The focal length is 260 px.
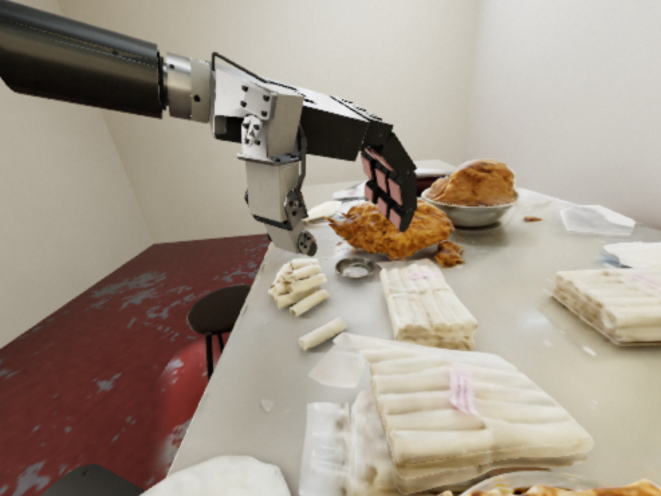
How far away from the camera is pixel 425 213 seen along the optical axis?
59.4cm

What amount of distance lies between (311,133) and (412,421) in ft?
0.810

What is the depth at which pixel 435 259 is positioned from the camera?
0.574m

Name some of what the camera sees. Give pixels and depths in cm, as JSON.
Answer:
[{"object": "roll", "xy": [305, 342], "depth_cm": 36.3}, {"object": "brown food scrap", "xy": [445, 260], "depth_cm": 54.7}, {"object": "translucent plastic sheet", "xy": [589, 215], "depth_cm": 72.4}]

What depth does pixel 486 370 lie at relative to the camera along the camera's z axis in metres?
0.249

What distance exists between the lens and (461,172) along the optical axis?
2.249 feet

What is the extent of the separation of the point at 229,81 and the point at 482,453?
30.2cm

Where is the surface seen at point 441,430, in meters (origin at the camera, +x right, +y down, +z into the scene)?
(0.085, 0.139, 0.200)

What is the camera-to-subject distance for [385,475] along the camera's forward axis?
196mm

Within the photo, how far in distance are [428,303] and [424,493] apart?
214 mm

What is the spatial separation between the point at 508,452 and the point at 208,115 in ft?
1.116

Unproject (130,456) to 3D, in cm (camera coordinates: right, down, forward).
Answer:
(-80.0, 83.1, 103.4)

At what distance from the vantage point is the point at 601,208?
0.763 meters

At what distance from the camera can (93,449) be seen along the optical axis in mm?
1068

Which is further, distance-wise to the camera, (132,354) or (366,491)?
(132,354)

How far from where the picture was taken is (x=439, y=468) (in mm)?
183

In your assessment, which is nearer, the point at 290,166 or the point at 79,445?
the point at 290,166

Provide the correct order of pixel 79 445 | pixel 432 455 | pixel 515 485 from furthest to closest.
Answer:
pixel 79 445
pixel 432 455
pixel 515 485
